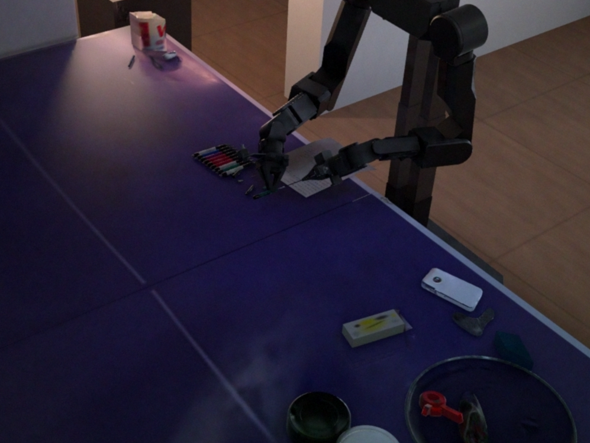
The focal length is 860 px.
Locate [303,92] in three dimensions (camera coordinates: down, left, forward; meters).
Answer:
(-0.390, -0.025, 2.597)

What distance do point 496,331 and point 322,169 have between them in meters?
0.65

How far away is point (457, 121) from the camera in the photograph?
2.47 meters

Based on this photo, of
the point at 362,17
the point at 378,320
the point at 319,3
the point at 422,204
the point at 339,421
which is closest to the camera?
the point at 339,421

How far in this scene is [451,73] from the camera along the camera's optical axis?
234.5 cm

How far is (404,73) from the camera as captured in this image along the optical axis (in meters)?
2.68

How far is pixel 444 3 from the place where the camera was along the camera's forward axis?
2.32 m

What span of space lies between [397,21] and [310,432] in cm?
120.7

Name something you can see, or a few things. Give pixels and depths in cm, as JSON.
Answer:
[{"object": "cardboard pen box", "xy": [358, 328], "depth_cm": 208.7}, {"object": "white rounded slab", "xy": [455, 293], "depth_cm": 222.4}, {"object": "red pronged ring", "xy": [433, 399], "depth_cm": 193.4}, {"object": "white carton", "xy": [149, 23], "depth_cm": 317.6}, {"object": "short black cylinder", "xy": [321, 409], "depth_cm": 186.4}]

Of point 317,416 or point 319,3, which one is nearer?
point 317,416

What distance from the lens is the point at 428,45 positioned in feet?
8.59

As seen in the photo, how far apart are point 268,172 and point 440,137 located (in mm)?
505

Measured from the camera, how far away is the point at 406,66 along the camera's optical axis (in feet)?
8.73

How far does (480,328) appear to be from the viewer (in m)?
2.14

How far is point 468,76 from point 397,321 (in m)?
0.72

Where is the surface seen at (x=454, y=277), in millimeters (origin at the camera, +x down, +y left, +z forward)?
(148, -420, 2274)

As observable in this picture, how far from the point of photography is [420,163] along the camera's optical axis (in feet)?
8.11

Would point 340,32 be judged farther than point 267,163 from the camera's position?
Yes
